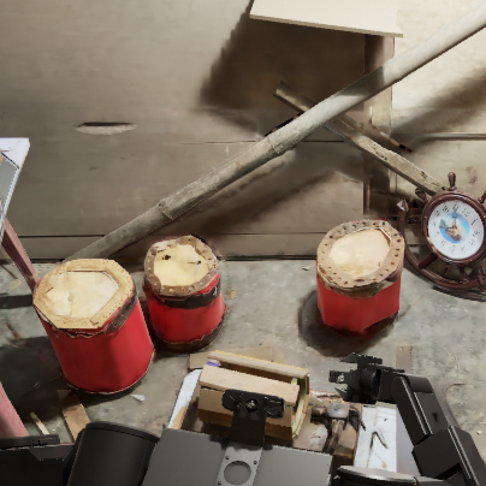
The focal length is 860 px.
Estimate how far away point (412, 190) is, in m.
2.55
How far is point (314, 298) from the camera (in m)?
2.49
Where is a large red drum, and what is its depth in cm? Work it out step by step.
Pixel: (108, 355)
Endpoints: (72, 259), (116, 391)
Size in the image = √((116 - 72)² + (391 - 259)²) = 139 px
Actual size ≈ 35.3 cm
Depth = focal length × actual size / size in the image = 860 × 35.3 / 139 = 218.4 cm
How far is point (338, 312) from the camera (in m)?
2.30
